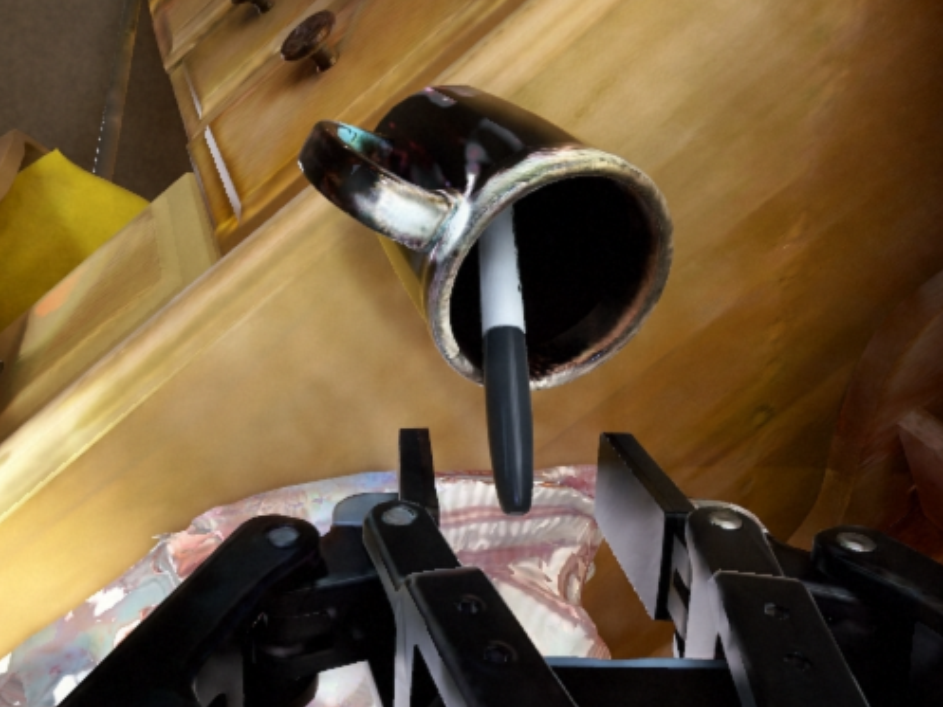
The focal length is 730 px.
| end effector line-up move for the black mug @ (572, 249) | right: 3.4 cm and up: 3.7 cm |
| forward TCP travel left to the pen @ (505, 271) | 4.9 cm |
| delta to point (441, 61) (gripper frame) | left: 0.4 cm, up: 10.4 cm and forward: 15.3 cm |
